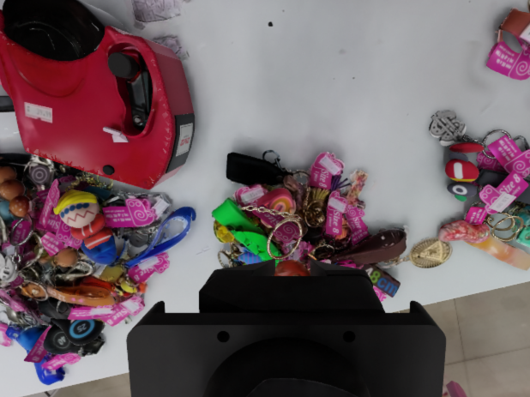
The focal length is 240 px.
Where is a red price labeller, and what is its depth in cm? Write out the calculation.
Position in the image: (117, 130)
Edges: (50, 159), (114, 17)
Size in pixels = √((114 − 50)² + (159 − 17)²) = 156 px
Actual size ≈ 13.3 cm
Distance = focal length × actual size ÷ size in pixels = 240 × 13.3 ÷ 156 = 20.5 cm
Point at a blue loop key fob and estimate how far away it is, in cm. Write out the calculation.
Position in the image: (187, 213)
Edges: (139, 263), (193, 209)
Size in pixels = √((193 − 139)² + (263 − 209)²) = 76 px
Actual size ≈ 8.8 cm
Distance = focal length × actual size ÷ size in pixels = 240 × 8.8 ÷ 76 = 27.8 cm
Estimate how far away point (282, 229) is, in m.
0.198
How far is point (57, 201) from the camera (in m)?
0.228
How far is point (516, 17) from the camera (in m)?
0.203
